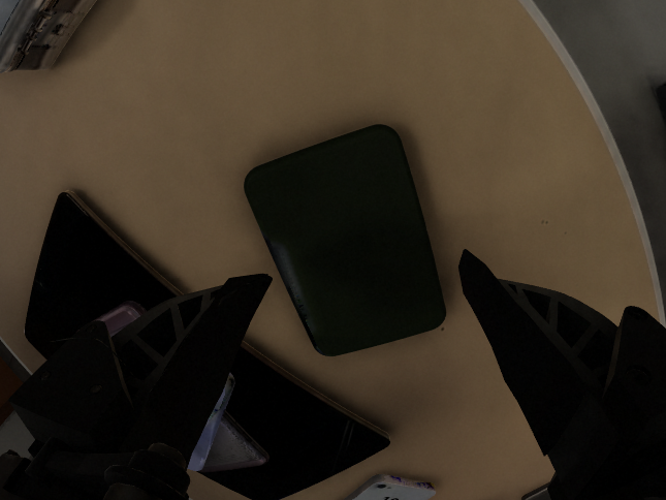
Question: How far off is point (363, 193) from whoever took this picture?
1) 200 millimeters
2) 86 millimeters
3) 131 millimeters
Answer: 3

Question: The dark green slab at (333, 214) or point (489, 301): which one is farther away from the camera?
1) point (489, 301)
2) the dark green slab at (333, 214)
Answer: 2

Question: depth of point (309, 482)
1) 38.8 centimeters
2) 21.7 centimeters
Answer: 2

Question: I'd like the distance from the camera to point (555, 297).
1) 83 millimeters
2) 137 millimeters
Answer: 1

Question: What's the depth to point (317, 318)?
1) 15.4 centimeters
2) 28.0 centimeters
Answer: 1

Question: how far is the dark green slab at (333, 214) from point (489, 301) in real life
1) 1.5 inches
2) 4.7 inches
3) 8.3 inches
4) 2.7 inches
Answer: 4

